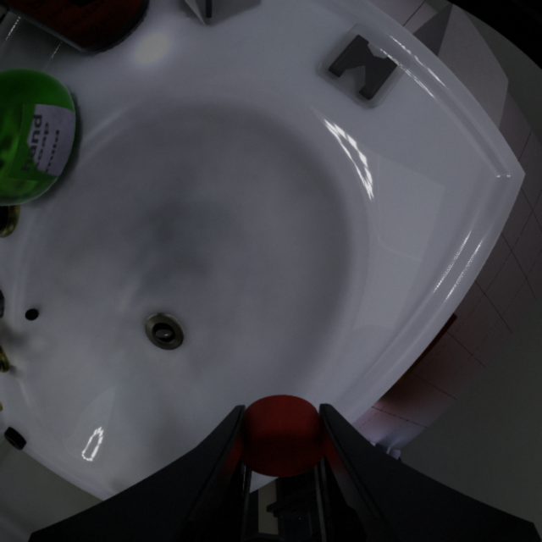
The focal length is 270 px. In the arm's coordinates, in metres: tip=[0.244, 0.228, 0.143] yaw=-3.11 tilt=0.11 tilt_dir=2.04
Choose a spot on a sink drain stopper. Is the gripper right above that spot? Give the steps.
Sink drain stopper: at (168, 335)
Where the gripper would land: (268, 259)
Error right in the image ~ -0.149 m
Error up in the image ~ -0.122 m
Image right, in the arm's axes = (cos(yaw), sin(yaw)) = (cos(-3.11), sin(-3.11)) = (-1.000, -0.032)
Image up, in the arm's axes = (-sin(yaw), cos(yaw)) = (0.032, -1.000)
Move = error right * image right + error up * image up = -0.149 * (-1.000, -0.032) + (-0.122) * (0.032, -1.000) = (0.145, 0.127) m
Target = tip + move = (0.244, 0.228) + (0.145, 0.127) = (0.389, 0.355) m
Length of the move = sqrt(0.145**2 + 0.127**2) = 0.193 m
Lined up (within 0.02 m)? 0.193 >= 0.02, so no
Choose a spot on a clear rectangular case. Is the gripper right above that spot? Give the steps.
Clear rectangular case: at (357, 63)
Where the gripper would land: (268, 259)
Error right in the image ~ 0.059 m
Error up in the image ~ 0.161 m
Image right, in the arm's axes = (cos(yaw), sin(yaw)) = (cos(-3.11), sin(-3.11)) = (-1.000, -0.032)
Image up, in the arm's axes = (-sin(yaw), cos(yaw)) = (0.032, -1.000)
Move = error right * image right + error up * image up = 0.059 * (-1.000, -0.032) + 0.161 * (0.032, -1.000) = (-0.054, -0.163) m
Target = tip + move = (0.244, 0.228) + (-0.054, -0.163) = (0.190, 0.065) m
Length of the move = sqrt((-0.054)**2 + (-0.163)**2) = 0.172 m
Lined up (within 0.02 m)? 0.172 >= 0.02, so no
